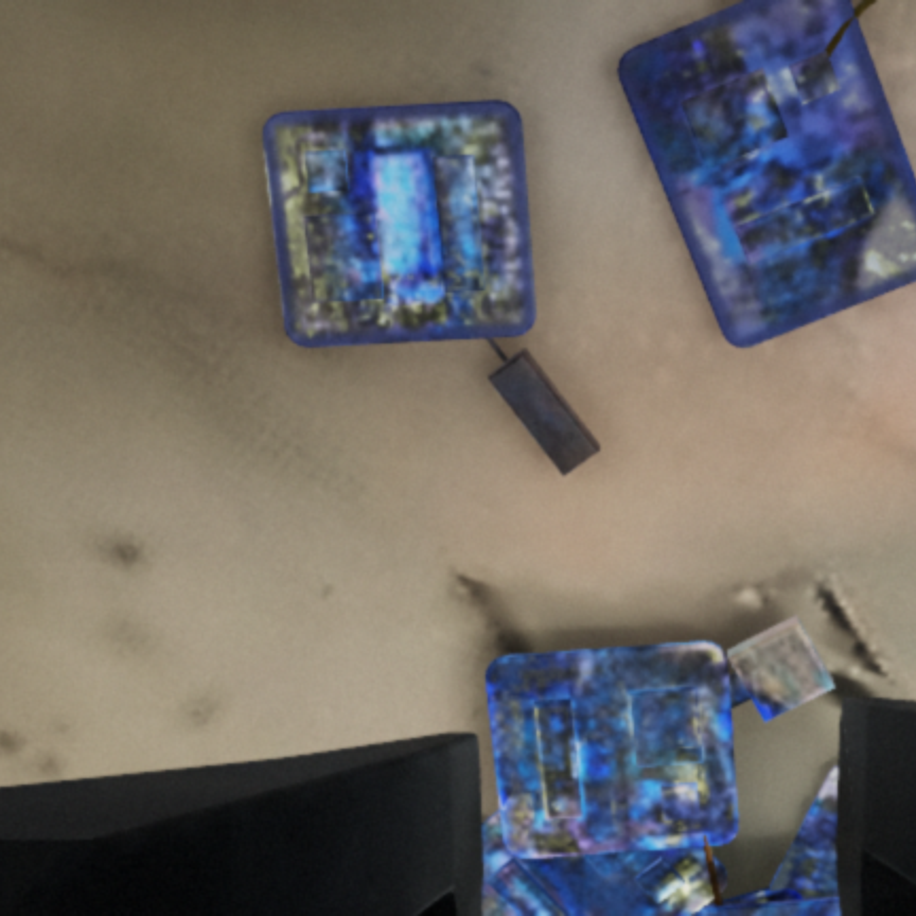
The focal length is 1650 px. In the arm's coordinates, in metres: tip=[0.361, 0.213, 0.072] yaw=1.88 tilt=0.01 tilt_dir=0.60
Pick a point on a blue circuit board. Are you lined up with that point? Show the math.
Blue circuit board: at (367, 202)
Spot straight below the gripper: (660, 461)
Error right in the image ≈ -0.037 m
Error up in the image ≈ 0.034 m
Image right, in the arm's axes = (cos(yaw), sin(yaw)) = (cos(1.88), sin(1.88)) = (-0.304, 0.953)
Image up, in the arm's axes = (-sin(yaw), cos(yaw)) = (-0.953, -0.304)
Move = error right × image right + error up × image up = -0.037 × (-0.304, 0.953) + 0.034 × (-0.953, -0.304) = (-0.021, -0.046) m
Target = tip + move = (0.361, 0.213) + (-0.021, -0.046) = (0.340, 0.167) m
Distance to move = √((-0.021)² + (-0.046)²) = 0.051 m
Lined up (within 0.02 m)? 0.051 ≥ 0.02, so no
